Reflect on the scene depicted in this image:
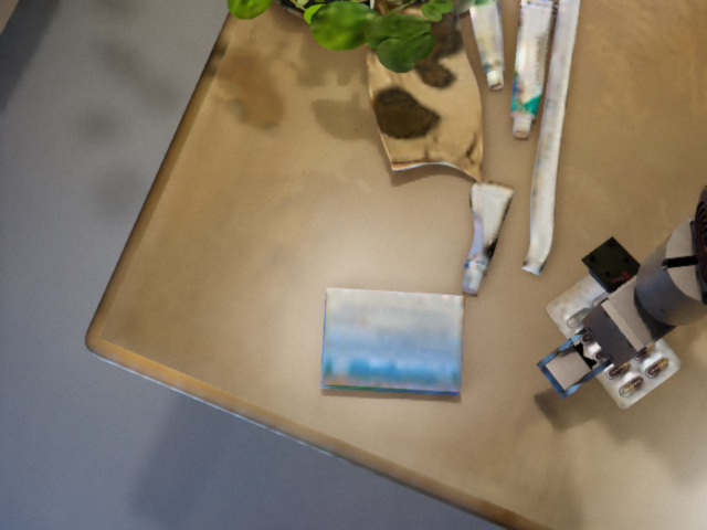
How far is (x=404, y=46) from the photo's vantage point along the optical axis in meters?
0.948

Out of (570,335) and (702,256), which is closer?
(702,256)

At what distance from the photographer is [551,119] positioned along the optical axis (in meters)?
1.116

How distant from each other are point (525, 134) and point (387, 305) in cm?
17.6

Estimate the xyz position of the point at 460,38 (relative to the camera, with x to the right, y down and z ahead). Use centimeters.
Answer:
(8.5, -18.2, 112.7)

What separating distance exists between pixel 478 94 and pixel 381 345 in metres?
0.219

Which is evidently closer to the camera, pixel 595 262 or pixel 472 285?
pixel 595 262

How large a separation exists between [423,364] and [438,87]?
0.222 metres

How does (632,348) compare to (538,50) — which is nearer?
(632,348)

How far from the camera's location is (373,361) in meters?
1.061

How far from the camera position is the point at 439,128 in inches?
43.25

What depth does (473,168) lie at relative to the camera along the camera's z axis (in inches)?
43.39

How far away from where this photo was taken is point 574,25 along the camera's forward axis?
113.4 centimetres

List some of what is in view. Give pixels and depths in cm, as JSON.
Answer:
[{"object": "green potted plant", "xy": [362, 21], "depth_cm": 94.0}, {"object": "short white tube", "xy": [491, 203], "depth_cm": 110.8}, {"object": "white wrapped straw", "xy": [561, 43], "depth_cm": 112.7}]

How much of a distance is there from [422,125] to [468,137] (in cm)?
4.1

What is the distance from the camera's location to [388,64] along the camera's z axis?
3.109ft

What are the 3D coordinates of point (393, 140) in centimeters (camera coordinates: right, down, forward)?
(3.1, -9.5, 107.1)

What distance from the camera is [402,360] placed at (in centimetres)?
106.1
